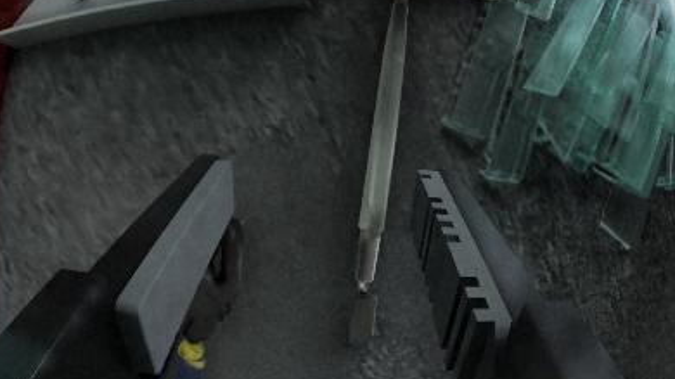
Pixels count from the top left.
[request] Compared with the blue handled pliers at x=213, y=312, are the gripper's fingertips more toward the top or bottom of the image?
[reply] top
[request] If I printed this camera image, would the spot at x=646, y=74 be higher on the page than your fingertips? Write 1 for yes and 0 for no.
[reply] 1
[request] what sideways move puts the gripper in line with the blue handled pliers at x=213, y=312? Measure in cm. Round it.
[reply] 6 cm left
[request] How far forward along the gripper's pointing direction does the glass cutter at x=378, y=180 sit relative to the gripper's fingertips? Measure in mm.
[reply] 98 mm
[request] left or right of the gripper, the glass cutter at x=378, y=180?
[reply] right
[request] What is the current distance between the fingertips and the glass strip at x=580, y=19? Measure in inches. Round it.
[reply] 7 in
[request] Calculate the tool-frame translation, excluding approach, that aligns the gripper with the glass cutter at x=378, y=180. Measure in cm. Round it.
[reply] 2 cm right; 4 cm down
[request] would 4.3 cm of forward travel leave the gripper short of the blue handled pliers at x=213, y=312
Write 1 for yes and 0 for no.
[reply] 1
